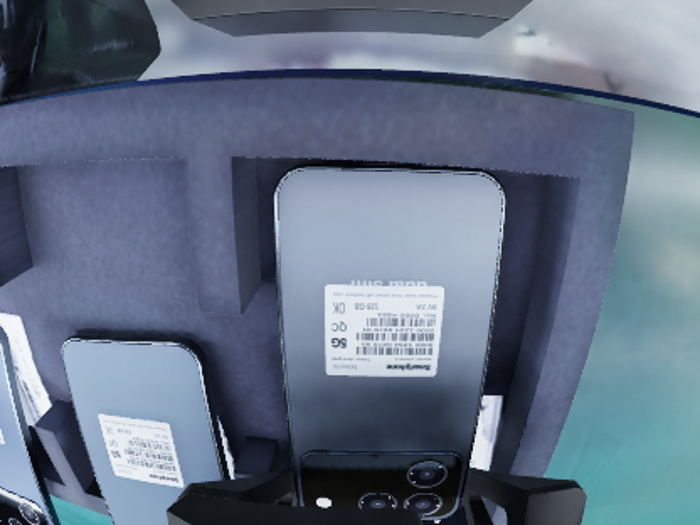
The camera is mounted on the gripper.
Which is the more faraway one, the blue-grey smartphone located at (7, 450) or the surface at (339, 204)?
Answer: The blue-grey smartphone located at (7, 450).
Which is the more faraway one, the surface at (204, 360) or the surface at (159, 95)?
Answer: The surface at (204, 360).
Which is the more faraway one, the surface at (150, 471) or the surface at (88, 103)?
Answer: The surface at (150, 471).
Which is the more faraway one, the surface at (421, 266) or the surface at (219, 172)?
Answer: The surface at (421, 266).
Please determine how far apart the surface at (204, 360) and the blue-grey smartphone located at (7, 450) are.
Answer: 163mm.
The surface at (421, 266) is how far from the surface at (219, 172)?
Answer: 70mm.
